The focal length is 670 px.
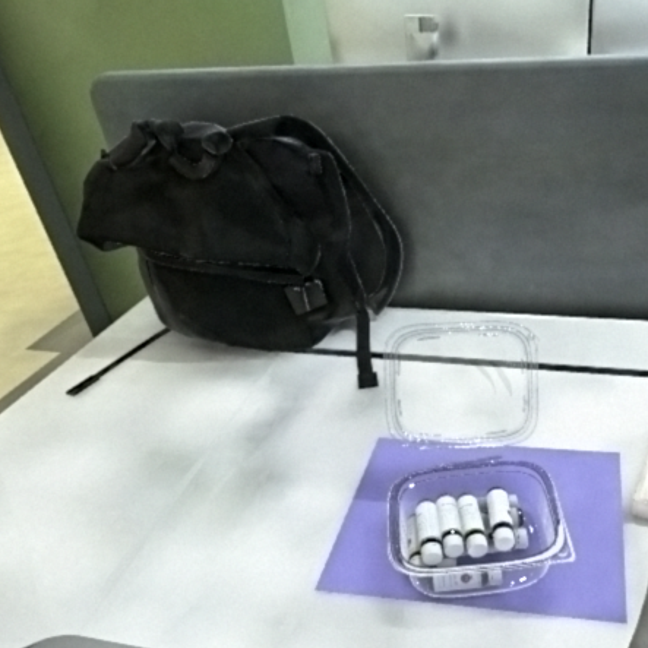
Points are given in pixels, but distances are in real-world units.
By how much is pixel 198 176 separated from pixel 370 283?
0.361 m

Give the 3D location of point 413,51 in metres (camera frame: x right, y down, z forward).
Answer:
(0.191, -0.535, 1.396)

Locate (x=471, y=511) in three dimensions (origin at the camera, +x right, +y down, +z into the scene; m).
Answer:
(0.162, 0.204, 0.695)

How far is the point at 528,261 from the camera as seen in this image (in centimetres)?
111.7

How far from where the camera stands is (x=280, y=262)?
1074mm

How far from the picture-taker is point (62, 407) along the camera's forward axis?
113.3 cm

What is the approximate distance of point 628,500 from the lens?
722mm

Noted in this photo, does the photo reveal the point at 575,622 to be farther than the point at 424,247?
No

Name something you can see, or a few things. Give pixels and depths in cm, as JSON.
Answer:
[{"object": "black bag", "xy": [264, 193], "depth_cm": 105.4}, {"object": "clear plastic container", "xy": [427, 367], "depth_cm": 77.0}]

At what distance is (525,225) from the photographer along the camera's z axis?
109.0 centimetres

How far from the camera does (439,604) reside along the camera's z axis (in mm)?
657

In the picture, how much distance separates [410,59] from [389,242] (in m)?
0.472

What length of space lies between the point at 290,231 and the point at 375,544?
20.00 inches

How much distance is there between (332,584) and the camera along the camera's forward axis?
2.323 feet

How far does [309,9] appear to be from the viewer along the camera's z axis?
205.0cm

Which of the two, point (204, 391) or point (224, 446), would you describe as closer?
point (224, 446)

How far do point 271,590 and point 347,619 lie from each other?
9.8 centimetres

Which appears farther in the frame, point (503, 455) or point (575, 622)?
point (503, 455)
